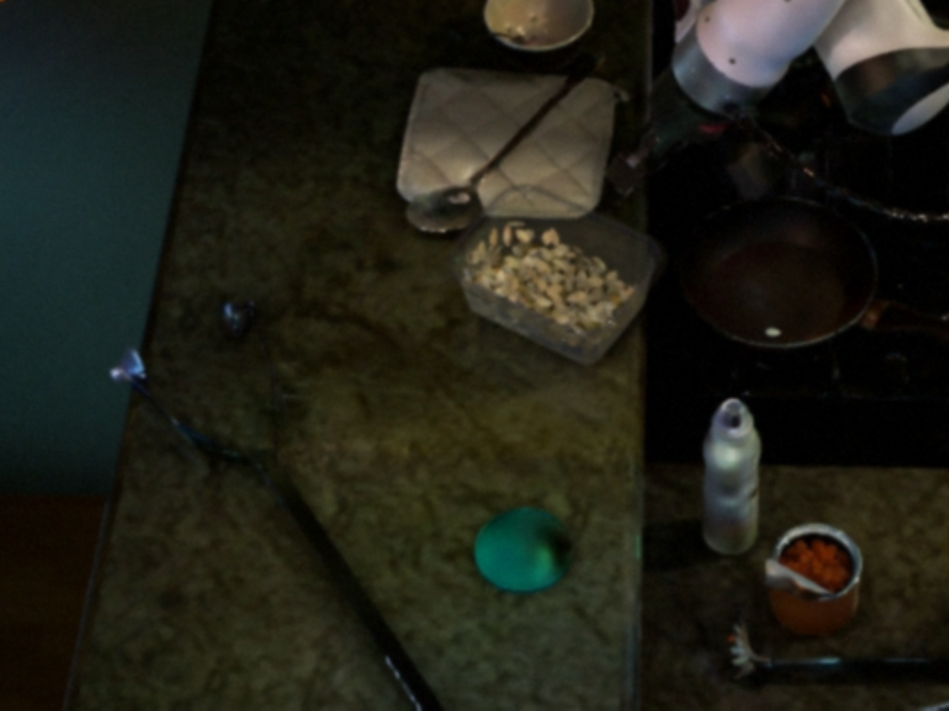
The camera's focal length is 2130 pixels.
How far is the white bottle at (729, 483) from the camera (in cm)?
193.6
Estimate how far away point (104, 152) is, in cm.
267.9
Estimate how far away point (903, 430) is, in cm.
214.1
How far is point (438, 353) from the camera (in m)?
2.014
